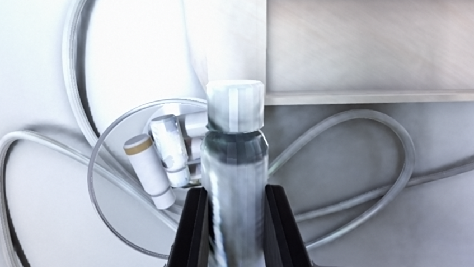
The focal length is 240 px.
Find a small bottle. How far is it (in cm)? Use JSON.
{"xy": [179, 176], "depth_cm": 19.0}
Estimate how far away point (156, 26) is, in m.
0.202
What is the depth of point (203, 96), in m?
0.219
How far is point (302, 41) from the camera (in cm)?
19.3
